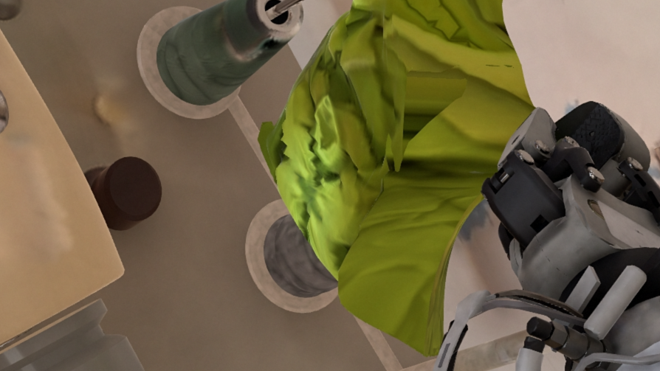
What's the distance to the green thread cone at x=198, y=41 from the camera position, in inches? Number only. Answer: 42.7
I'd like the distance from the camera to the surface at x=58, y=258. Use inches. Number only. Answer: 32.9
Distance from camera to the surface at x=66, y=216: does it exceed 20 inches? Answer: Yes
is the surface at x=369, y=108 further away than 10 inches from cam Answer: Yes
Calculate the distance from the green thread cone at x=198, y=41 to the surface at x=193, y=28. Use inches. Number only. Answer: 0.5
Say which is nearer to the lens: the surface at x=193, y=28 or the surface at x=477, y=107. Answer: surface at x=477, y=107
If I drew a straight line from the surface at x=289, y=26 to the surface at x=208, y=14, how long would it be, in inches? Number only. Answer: 2.4
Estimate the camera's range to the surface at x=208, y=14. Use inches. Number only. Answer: 42.7
